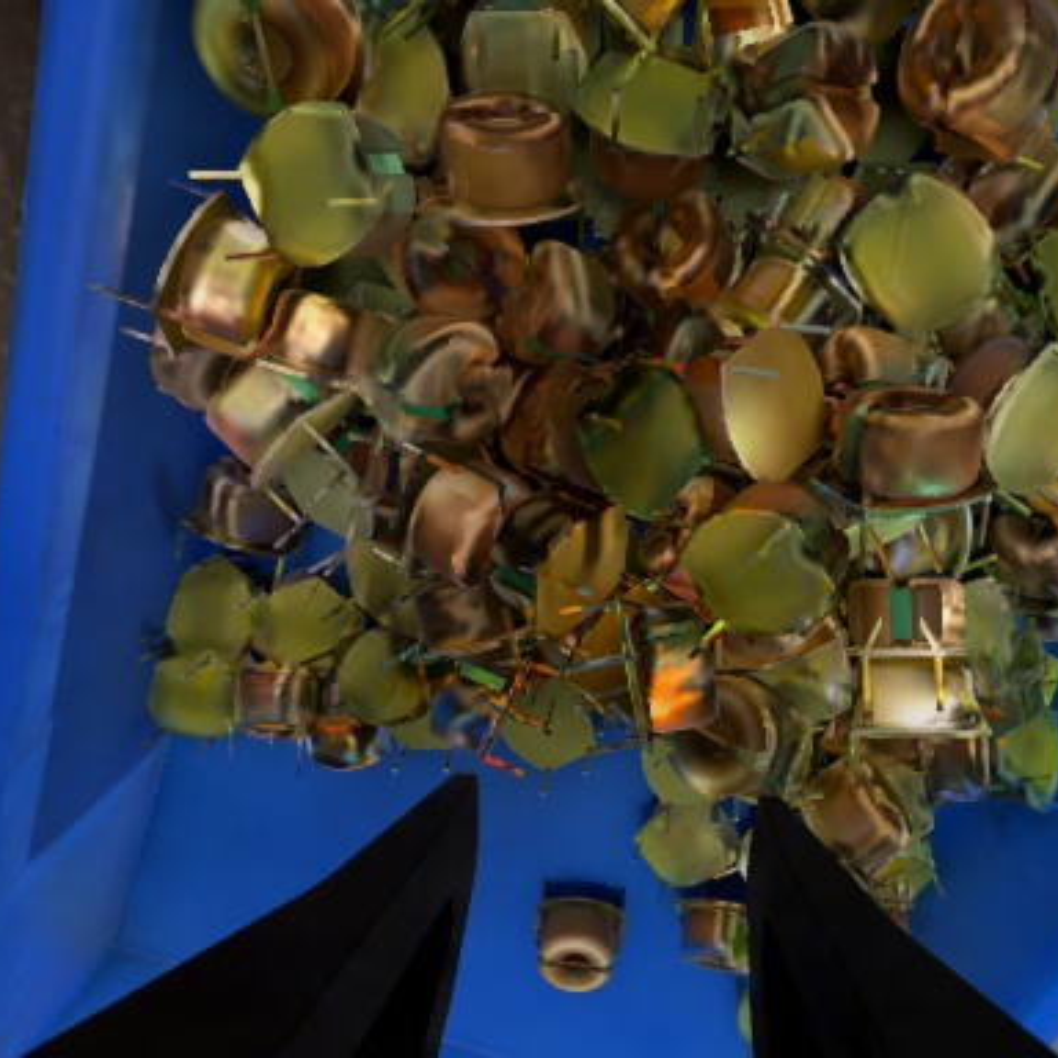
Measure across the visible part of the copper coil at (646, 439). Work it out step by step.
Real size ≈ 3.1 cm
Endpoints: (579, 378), (691, 479)
Size in pixels = √((691 − 579)² + (479 − 378)²) = 151 px
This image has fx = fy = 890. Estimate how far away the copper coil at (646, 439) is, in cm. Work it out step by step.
Depth = focal length × real size ÷ size in pixels = 890 × 3.1 ÷ 151 = 18.3 cm
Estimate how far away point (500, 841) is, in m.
0.31
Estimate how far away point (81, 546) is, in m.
0.20
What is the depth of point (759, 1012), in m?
0.10
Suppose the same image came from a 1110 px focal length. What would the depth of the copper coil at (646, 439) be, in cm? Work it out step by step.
Depth = focal length × real size ÷ size in pixels = 1110 × 3.1 ÷ 151 = 22.8 cm
